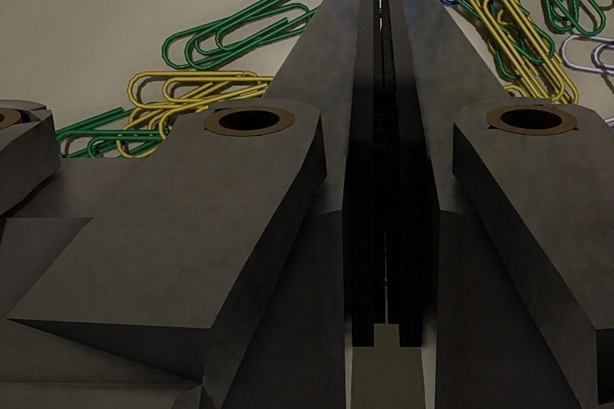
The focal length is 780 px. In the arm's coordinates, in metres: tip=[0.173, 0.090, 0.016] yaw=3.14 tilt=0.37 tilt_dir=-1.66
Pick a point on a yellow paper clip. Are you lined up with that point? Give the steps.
Yellow paper clip: pixel (239, 72)
Going straight down, the gripper lands at: (374, 66)
Gap right in the picture ≈ -0.027 m
Gap up in the picture ≈ -0.001 m
Picture right, in the arm's axes = (cos(yaw), sin(yaw)) = (cos(3.14), sin(3.14)) = (-1.000, 0.002)
Picture up, in the arm's axes = (-sin(yaw), cos(yaw)) = (-0.002, -1.000)
Move = gap right × picture right + gap up × picture up = -0.027 × (-1.000, 0.002) + (-0.001) × (-0.002, -1.000) = (0.027, 0.001) m
Goal = tip + move = (0.173, 0.090) + (0.027, 0.001) = (0.200, 0.091) m
Length of the move = √(0.027² + 0.001²) = 0.027 m
Lined up (within 0.02 m)? 0.027 ≥ 0.02, so no
